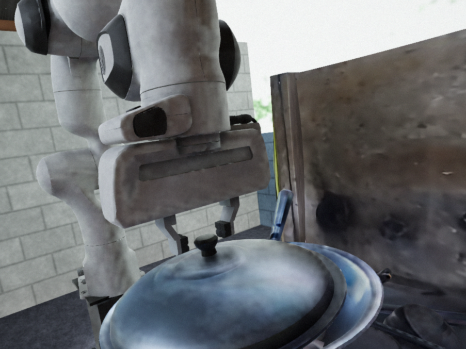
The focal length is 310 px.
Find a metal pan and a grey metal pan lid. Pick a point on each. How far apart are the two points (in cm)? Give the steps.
Metal pan: at (344, 332), depth ≈ 30.1 cm
Grey metal pan lid: at (250, 294), depth ≈ 27.5 cm
Gap across the image ≈ 10.5 cm
Depth gap = 30.1 - 27.5 = 2.6 cm
Total distance = √(gap across the image² + depth gap²) = √(10.5² + 2.6²) = 10.8 cm
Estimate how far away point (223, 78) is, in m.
0.309
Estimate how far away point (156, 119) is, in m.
0.275
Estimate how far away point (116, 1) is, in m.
0.479
